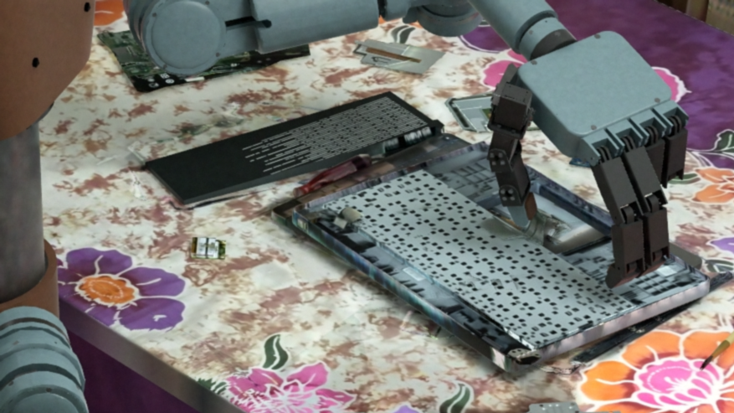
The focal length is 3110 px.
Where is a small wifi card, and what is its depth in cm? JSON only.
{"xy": [207, 250], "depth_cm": 266.7}
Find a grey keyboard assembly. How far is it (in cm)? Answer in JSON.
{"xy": [485, 269], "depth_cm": 261.6}
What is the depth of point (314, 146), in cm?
281.9
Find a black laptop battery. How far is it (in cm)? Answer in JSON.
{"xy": [259, 157], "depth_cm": 280.2}
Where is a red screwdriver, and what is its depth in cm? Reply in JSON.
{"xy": [356, 162], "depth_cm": 278.6}
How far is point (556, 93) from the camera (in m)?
2.543
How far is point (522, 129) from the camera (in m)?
2.551
